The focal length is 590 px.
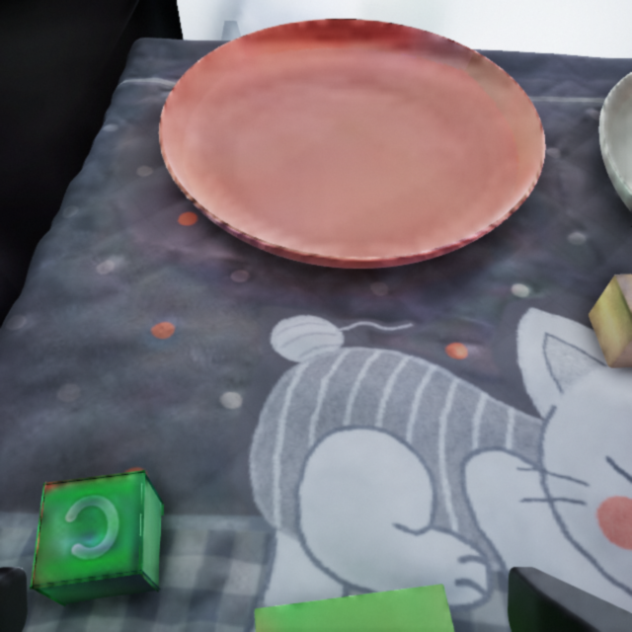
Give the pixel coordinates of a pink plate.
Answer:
[316,174]

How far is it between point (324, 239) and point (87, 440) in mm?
139

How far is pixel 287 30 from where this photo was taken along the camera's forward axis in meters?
0.359

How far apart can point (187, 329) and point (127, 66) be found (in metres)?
0.216

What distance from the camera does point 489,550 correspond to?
206 millimetres

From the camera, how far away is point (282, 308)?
0.857 ft

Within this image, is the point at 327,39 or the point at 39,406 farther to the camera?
the point at 327,39

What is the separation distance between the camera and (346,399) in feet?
0.783

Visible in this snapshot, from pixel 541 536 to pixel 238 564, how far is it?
4.20 inches

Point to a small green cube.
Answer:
(108,537)

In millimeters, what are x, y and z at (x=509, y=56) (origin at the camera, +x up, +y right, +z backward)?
(168, 125, -380)

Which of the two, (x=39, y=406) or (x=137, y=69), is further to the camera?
(x=137, y=69)

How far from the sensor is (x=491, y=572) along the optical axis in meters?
0.202

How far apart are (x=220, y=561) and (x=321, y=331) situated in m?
0.101

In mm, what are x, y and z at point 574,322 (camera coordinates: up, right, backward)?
(-3, 116, -264)

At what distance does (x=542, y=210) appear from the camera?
0.991ft

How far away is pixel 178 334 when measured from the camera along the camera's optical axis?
0.253 meters

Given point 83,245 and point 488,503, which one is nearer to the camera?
point 488,503

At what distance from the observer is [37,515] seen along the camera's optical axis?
21.1cm
